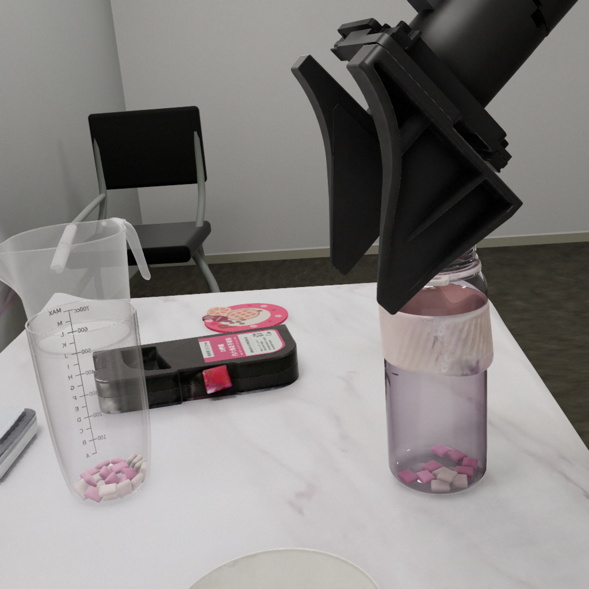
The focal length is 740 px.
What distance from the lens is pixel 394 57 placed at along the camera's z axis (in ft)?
0.996

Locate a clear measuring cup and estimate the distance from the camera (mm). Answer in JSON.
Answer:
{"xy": [99, 379], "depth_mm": 555}

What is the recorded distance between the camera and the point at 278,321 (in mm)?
979

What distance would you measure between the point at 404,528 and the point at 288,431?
183 millimetres

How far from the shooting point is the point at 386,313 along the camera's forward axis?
543mm

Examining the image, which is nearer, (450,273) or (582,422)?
(450,273)

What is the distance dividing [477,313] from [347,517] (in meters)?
0.182

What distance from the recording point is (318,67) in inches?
15.78

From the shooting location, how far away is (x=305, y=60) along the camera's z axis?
1.305 ft

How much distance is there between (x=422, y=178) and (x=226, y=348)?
0.498 m

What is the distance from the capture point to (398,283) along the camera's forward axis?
0.355 meters

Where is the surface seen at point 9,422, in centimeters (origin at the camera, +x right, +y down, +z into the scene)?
(-27.0, 12.1, 69.6)

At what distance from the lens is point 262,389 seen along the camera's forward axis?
2.561 feet

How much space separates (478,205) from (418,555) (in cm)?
27.3

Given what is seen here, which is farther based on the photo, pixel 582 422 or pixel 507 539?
pixel 582 422

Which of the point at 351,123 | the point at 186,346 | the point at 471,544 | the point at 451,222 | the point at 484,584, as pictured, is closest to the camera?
the point at 451,222

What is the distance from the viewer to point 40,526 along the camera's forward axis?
1.894 ft

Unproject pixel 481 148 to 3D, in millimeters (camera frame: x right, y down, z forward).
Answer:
(93, -73, 366)
